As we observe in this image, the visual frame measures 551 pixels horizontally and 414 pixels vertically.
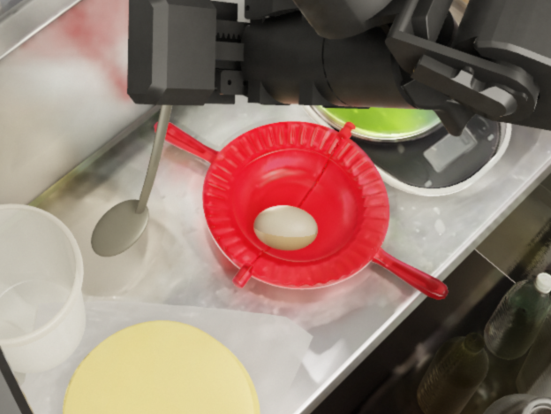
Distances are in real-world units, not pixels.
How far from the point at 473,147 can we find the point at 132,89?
46.1 centimetres

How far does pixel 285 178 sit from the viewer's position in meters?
0.91

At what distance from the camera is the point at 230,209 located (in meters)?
0.86

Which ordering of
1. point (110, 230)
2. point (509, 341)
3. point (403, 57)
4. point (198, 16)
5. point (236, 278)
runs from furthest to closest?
1. point (509, 341)
2. point (236, 278)
3. point (110, 230)
4. point (198, 16)
5. point (403, 57)

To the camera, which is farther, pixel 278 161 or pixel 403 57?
pixel 278 161

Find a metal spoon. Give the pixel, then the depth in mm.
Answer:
(131,217), 699 mm

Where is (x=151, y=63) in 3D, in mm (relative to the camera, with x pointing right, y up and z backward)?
(-65, 75, -514)

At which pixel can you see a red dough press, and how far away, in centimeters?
(244, 173), 88.8 centimeters

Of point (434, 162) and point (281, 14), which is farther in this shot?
point (434, 162)

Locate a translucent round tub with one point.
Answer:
(3,285)

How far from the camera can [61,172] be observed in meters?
0.87

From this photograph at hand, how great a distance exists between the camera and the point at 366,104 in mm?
520

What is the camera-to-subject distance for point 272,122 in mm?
943

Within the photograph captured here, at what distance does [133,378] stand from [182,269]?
4.37 inches

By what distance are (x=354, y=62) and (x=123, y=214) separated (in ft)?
0.86

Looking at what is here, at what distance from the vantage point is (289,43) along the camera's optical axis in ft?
1.74

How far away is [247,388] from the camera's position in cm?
80.3

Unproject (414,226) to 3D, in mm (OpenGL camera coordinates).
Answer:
(127, -17, -896)

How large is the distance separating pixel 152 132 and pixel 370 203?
0.725 ft

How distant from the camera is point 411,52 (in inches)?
17.69
